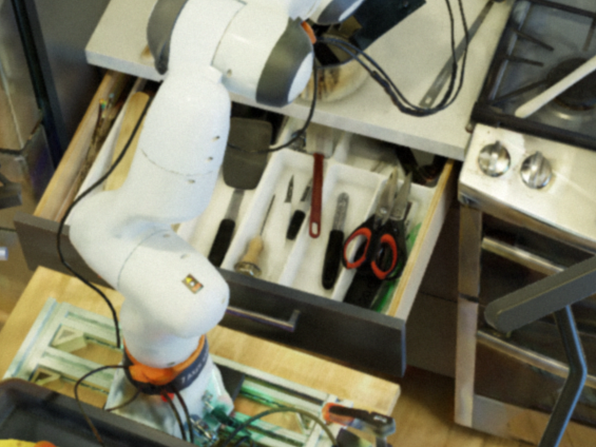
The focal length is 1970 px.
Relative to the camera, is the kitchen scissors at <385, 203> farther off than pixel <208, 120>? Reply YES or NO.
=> YES
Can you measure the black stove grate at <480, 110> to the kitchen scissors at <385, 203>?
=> 0.8 ft
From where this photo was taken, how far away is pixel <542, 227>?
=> 10.2 ft
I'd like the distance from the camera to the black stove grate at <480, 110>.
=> 10.3 ft
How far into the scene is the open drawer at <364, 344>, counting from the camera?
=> 10.2 ft
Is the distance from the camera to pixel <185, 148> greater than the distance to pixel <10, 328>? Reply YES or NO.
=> NO
